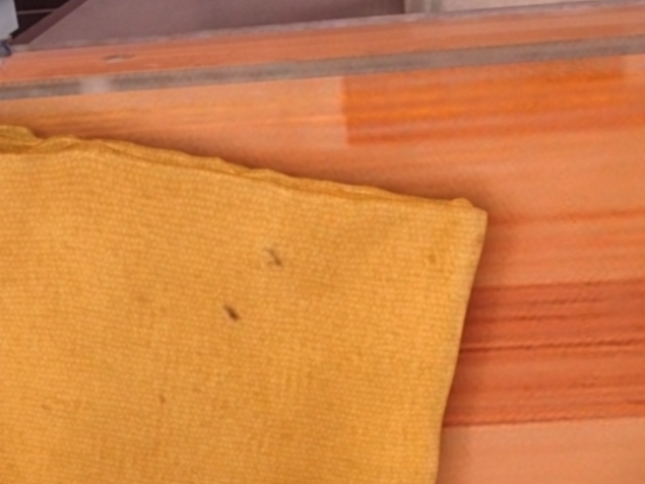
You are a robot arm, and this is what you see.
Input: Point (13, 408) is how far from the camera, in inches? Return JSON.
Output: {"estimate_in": 9.9}
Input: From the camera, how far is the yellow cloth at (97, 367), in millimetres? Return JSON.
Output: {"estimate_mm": 249}
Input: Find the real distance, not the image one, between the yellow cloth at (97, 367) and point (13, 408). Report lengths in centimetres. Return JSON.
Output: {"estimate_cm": 1.9}
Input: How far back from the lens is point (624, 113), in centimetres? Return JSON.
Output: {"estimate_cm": 23.7}
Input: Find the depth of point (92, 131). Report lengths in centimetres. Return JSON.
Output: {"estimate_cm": 24.3}
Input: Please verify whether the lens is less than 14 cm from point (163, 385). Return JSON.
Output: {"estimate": false}
